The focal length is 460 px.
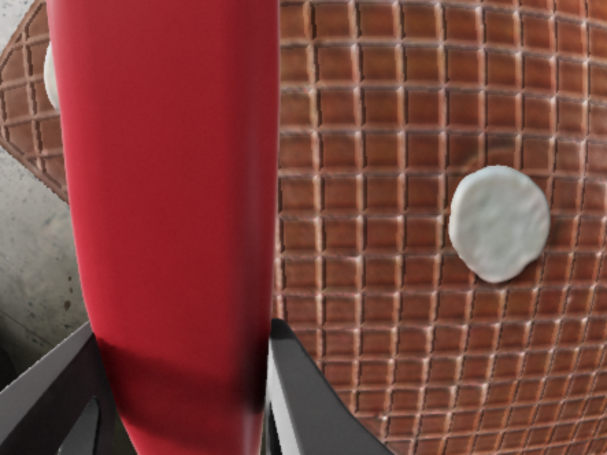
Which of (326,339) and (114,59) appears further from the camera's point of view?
(326,339)

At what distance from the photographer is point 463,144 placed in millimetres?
159

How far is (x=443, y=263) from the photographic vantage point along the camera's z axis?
17.2cm

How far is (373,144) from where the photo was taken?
159mm

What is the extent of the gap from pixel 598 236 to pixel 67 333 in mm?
535

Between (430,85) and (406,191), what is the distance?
38mm

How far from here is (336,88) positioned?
153mm

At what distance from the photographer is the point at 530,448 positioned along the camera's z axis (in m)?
0.20

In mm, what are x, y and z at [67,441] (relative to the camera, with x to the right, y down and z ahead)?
(-40, 36, 65)

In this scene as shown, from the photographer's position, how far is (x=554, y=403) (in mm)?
192

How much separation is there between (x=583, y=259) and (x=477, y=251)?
0.172 feet

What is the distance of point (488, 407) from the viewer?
19.1 centimetres

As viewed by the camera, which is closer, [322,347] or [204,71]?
[204,71]

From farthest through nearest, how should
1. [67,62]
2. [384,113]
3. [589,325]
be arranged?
[589,325]
[384,113]
[67,62]

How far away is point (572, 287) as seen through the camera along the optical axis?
0.17 metres

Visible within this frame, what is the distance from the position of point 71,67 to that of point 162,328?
4.0 centimetres

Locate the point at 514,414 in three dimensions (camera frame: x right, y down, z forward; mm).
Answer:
(103, 85, 193)

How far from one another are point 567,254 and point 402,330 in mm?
77

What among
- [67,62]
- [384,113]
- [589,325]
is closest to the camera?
[67,62]

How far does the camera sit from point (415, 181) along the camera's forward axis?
163 mm

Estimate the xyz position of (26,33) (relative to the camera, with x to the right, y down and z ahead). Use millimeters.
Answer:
(-101, -77, 144)

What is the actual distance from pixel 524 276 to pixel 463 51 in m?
0.09

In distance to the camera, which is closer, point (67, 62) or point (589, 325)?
point (67, 62)
